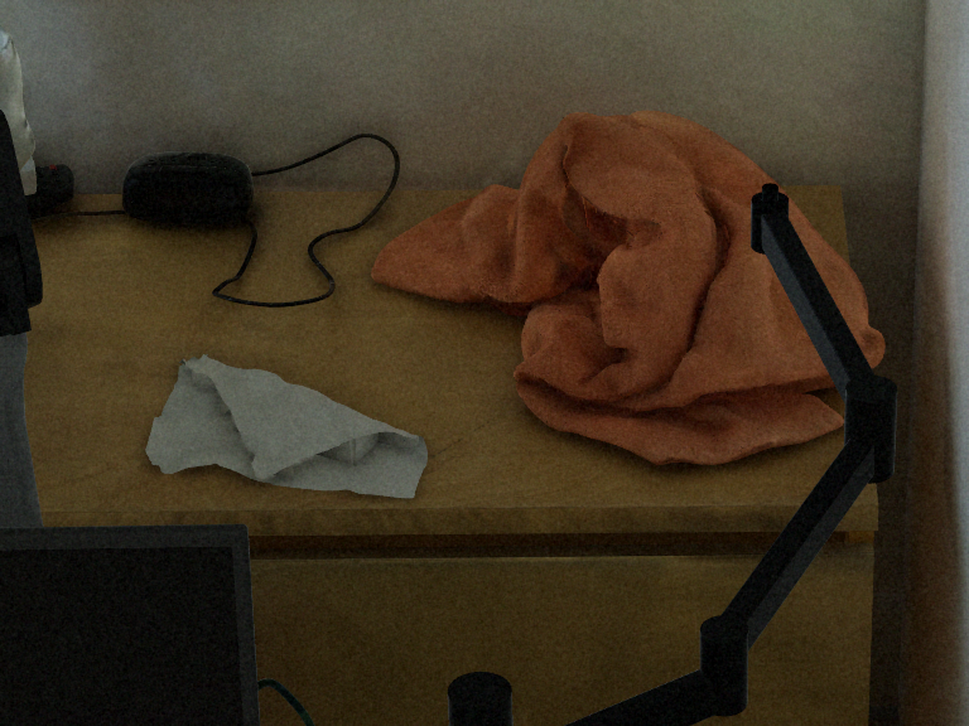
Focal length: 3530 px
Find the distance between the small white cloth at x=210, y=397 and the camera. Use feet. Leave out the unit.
8.7
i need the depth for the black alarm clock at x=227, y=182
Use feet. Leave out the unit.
9.4
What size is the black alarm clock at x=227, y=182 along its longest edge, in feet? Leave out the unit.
0.4
